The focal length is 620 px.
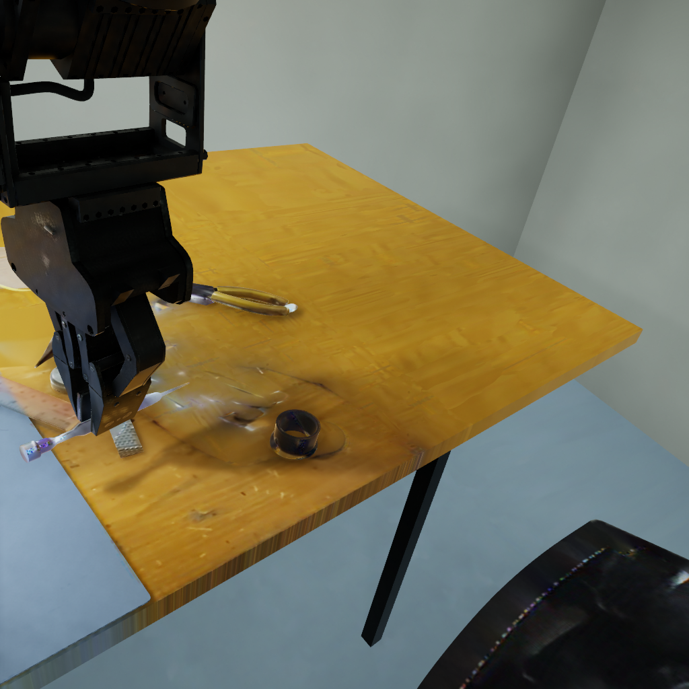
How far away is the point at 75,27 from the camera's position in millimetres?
233

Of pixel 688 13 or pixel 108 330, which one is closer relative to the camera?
pixel 108 330

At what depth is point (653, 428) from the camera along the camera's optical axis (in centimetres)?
185.4

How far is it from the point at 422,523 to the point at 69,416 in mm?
702

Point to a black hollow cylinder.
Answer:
(286, 451)

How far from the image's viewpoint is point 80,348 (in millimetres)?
330

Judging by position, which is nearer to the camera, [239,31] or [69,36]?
[69,36]

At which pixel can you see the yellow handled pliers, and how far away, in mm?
[200, 295], 558 mm

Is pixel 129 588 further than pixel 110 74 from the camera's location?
Yes

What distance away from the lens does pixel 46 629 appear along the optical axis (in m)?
0.30

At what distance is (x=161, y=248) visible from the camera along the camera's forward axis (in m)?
0.31

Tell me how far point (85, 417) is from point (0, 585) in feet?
0.32

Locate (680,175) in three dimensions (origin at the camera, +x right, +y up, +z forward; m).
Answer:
(0.896, 0.449, 1.647)

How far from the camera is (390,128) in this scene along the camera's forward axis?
5.155 feet

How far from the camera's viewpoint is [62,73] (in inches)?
9.93

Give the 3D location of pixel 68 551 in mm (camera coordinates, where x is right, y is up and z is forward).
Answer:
(-151, -113, 339)

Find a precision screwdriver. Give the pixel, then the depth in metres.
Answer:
[35,449], 0.342 metres

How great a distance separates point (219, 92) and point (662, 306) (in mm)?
1325

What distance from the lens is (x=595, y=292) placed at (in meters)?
1.93

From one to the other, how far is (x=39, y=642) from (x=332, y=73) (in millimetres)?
1339
